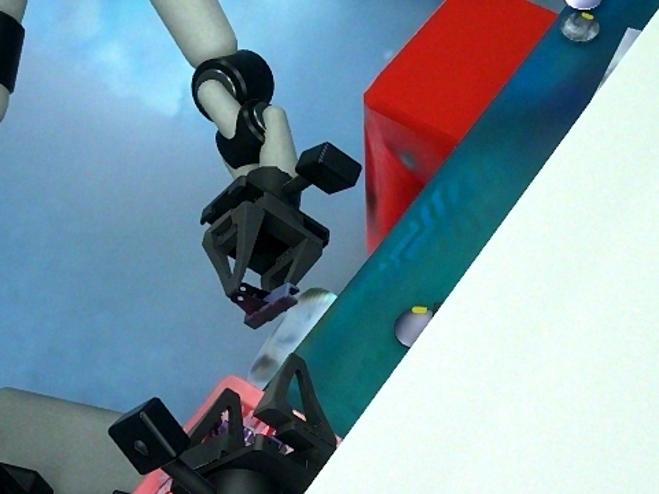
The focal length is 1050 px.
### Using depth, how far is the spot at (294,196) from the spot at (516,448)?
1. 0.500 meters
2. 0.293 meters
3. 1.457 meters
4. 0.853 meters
1

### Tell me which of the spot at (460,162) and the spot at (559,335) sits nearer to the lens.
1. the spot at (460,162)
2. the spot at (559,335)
2

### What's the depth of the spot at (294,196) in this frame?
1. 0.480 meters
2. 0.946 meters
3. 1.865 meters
2

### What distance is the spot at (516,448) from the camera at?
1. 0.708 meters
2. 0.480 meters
2

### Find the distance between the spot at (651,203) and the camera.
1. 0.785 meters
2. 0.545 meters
2

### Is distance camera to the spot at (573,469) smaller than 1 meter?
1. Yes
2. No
1

